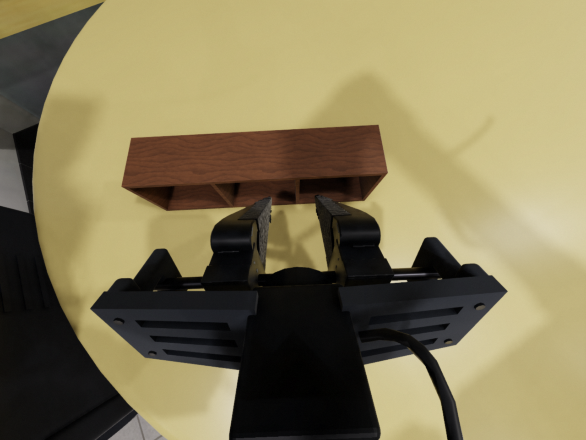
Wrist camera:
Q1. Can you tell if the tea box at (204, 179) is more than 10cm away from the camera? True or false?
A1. True

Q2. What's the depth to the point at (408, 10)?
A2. 34.3cm

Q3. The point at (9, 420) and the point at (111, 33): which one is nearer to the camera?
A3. The point at (9, 420)

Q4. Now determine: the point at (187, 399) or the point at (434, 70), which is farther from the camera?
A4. The point at (434, 70)

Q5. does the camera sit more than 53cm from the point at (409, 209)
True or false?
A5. False

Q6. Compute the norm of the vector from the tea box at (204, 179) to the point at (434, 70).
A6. 36.0cm

